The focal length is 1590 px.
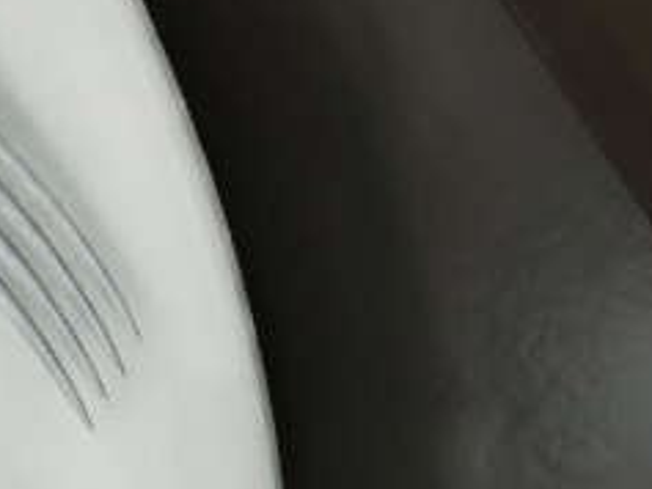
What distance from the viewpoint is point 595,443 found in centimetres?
15.6

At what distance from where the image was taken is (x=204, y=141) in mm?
166

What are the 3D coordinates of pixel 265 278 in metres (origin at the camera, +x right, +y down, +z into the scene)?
(-0.006, 0.004, 0.169)

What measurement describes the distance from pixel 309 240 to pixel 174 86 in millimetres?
31

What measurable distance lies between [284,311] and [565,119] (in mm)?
40

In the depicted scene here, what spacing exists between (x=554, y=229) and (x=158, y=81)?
40mm

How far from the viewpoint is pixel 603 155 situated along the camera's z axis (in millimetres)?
145

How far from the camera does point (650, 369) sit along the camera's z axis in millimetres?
150

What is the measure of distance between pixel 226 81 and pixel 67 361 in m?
0.04

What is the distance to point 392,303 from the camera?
6.37 inches

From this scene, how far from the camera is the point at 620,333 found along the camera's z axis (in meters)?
0.15

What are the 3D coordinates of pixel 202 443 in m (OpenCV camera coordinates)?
(-0.012, 0.020, 0.156)

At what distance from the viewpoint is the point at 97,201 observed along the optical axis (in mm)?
158

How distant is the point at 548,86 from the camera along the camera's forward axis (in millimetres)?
145

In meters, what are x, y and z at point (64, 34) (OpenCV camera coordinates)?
(-0.024, -0.020, 0.148)

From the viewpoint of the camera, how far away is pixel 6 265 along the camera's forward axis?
0.558 ft
